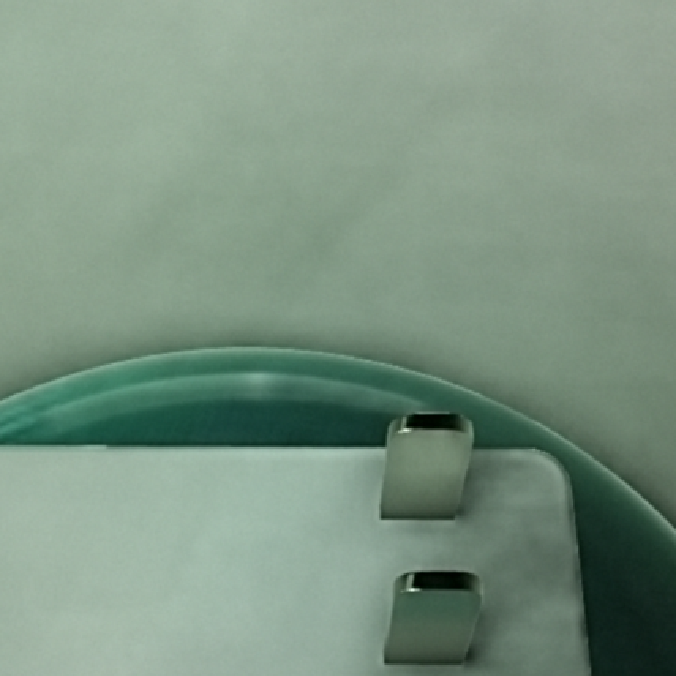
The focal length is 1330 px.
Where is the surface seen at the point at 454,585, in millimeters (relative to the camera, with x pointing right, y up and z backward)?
(8, -17, -92)

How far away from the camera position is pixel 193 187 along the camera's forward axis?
0.841ft

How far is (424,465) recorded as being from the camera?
103 mm

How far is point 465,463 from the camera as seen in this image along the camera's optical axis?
0.10 metres

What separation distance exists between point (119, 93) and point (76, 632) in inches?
7.06

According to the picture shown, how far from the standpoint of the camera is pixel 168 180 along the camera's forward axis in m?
0.26

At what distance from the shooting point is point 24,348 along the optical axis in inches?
9.27

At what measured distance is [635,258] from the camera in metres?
0.25

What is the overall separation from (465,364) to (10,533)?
0.448 feet

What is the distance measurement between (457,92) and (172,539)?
178mm

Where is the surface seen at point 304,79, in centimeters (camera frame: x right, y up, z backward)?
(-0.7, 5.2, -27.2)

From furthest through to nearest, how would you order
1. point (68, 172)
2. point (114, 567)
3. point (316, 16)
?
point (316, 16) → point (68, 172) → point (114, 567)

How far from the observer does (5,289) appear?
0.794ft

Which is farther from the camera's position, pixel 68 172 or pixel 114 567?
pixel 68 172

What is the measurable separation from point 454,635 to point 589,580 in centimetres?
9.6

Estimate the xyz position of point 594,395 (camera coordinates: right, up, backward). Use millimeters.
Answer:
(45, -10, -235)

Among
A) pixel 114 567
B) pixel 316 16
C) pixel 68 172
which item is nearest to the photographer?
pixel 114 567

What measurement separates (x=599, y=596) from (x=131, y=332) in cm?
9.7

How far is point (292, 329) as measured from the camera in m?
0.24

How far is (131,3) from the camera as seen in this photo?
0.924 feet

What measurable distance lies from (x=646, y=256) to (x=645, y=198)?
0.01m

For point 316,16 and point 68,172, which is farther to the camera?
point 316,16
